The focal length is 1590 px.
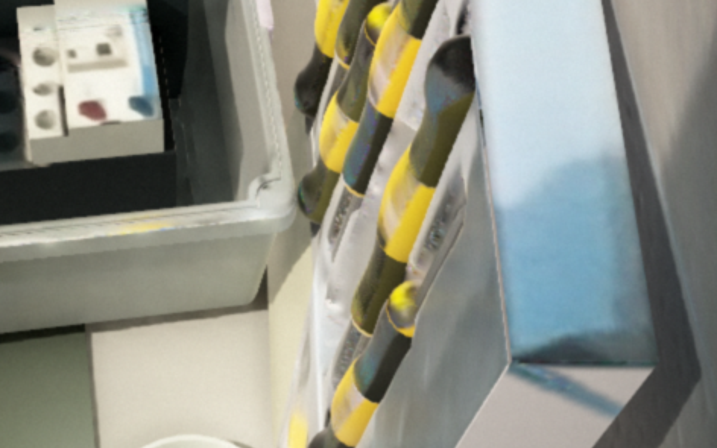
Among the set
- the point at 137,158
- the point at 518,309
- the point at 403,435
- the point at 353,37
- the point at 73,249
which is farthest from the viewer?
the point at 137,158

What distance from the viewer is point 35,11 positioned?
463 mm

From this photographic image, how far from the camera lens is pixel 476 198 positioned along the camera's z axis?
27.3 cm

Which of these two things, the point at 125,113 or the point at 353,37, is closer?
the point at 353,37

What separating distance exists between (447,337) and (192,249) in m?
0.17

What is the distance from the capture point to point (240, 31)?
0.47 metres

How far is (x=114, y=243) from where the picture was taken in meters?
0.43

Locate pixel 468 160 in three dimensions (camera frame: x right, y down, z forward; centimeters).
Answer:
(1.9, -1.1, 27.9)

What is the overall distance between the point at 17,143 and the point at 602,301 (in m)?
0.25

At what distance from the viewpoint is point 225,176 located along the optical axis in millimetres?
509

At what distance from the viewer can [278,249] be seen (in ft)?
1.62

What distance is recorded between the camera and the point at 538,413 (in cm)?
26.6

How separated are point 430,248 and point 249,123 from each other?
165 mm

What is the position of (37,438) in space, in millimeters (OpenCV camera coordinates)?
(-95, 64, 475)

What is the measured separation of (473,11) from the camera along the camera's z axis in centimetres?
28.4

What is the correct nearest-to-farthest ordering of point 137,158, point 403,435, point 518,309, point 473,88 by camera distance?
point 518,309 < point 473,88 < point 403,435 < point 137,158

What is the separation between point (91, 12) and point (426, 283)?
186mm

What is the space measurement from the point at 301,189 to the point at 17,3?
0.10 metres

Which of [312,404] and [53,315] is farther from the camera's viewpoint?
[53,315]

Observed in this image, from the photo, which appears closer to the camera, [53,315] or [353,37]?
[353,37]

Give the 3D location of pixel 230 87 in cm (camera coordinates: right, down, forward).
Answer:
(-4.0, -4.3, 49.7)

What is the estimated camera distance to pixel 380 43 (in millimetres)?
335
